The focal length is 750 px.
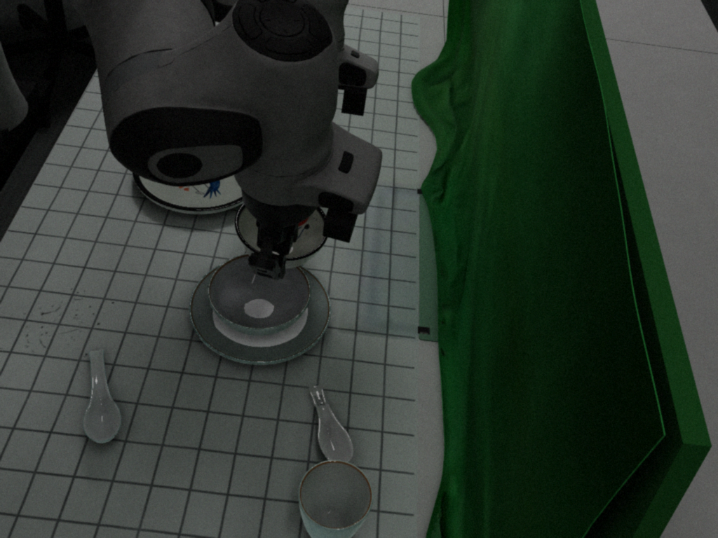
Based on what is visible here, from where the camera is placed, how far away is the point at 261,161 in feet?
1.99

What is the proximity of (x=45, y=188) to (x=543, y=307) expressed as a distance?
732 mm

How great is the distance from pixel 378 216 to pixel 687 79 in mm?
773

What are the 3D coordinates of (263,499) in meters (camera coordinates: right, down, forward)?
(-0.098, 0.239, 0.779)

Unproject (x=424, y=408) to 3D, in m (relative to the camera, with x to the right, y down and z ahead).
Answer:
(0.076, 0.163, 0.878)

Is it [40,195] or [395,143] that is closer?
[40,195]

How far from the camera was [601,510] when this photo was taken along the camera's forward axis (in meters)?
0.46

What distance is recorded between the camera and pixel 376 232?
3.517 ft

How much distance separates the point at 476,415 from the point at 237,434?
264 millimetres

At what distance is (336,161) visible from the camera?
64.8 cm

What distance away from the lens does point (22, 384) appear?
2.754 feet

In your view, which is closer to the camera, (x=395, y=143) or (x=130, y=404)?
(x=130, y=404)

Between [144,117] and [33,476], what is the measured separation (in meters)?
0.44

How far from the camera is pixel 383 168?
1.17m

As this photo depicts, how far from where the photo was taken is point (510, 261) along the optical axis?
832 mm

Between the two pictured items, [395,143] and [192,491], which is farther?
[395,143]

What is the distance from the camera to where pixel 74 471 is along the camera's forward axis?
0.78 meters
